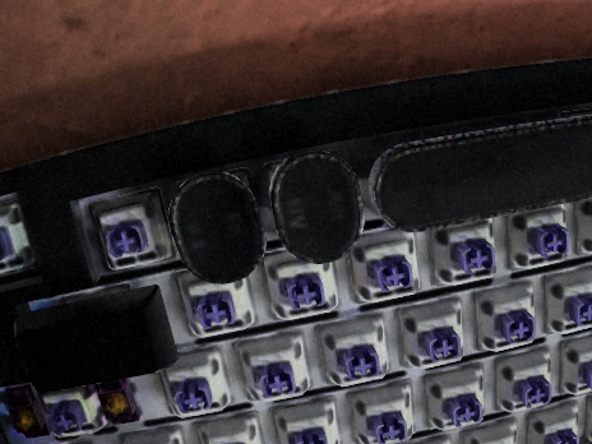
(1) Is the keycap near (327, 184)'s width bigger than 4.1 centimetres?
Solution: No.
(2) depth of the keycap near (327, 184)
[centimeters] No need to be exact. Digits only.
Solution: 11
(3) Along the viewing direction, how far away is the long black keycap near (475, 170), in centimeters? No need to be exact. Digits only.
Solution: 11
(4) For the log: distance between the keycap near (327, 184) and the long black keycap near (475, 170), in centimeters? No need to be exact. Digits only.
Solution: 3
